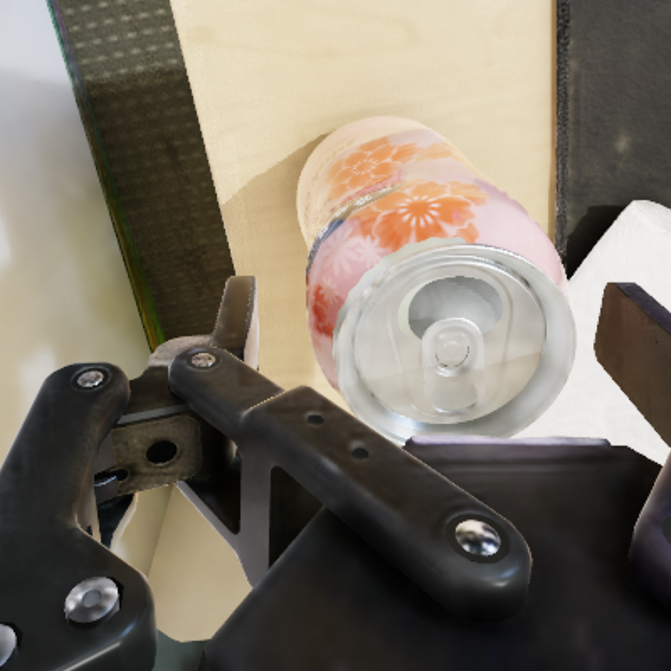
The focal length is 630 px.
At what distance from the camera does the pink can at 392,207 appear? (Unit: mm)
roughly 143 mm
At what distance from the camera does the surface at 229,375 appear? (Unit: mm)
roughly 109 mm
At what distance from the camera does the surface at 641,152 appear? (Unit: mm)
roughly 242 mm
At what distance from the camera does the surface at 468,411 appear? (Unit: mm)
roughly 155 mm
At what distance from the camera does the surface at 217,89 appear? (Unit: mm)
roughly 225 mm
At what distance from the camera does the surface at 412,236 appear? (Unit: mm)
roughly 137 mm
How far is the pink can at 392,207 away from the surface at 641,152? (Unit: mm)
roughly 151 mm
